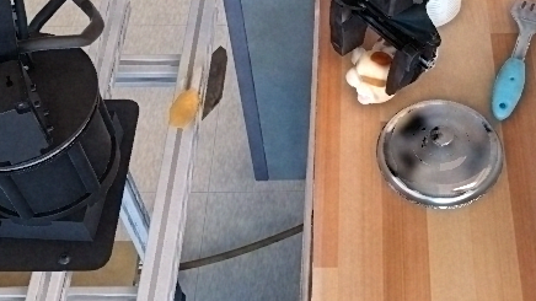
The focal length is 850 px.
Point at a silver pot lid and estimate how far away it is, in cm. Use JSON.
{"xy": [438, 144], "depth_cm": 58.8}
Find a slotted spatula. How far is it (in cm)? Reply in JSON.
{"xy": [512, 70], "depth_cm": 63.8}
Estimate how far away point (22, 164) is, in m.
0.48
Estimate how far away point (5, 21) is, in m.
0.45
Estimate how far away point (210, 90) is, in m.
0.67
